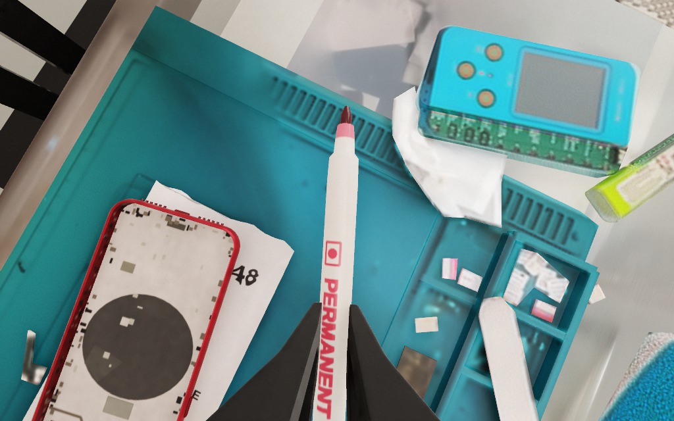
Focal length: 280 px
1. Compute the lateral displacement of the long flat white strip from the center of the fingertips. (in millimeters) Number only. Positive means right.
+91
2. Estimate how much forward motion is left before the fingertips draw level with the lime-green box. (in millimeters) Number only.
76
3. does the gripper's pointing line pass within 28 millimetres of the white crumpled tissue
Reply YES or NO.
NO.
